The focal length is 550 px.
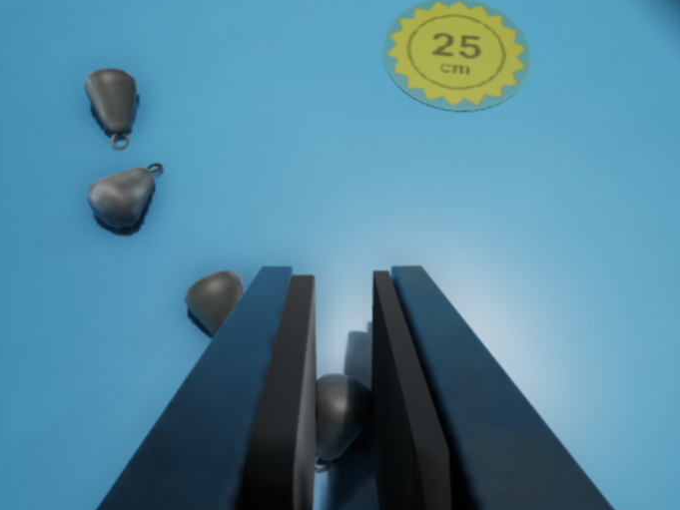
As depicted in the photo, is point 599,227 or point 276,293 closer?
point 276,293

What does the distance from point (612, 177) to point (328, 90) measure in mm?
53

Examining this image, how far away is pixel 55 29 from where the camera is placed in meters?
0.110

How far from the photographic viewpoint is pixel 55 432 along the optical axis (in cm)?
7.9

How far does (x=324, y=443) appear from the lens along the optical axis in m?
0.073

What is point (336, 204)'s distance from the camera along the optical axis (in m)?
0.094

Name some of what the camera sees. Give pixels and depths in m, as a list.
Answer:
- sinker [134, 187]: 0.089 m

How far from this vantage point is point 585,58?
0.353 feet

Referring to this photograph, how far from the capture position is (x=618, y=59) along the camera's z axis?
0.107 meters

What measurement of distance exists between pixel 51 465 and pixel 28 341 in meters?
0.019

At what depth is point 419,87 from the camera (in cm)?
10.4

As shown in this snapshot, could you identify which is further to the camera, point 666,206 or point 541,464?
point 666,206

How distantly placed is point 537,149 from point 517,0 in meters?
0.036

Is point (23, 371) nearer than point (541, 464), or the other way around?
point (541, 464)

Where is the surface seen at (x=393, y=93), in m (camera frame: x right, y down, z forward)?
(0.010, -0.030, 0.104)

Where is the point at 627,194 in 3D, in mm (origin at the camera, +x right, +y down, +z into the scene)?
(49, -10, 96)

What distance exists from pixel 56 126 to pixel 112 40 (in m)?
0.022

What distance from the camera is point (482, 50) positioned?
108 mm
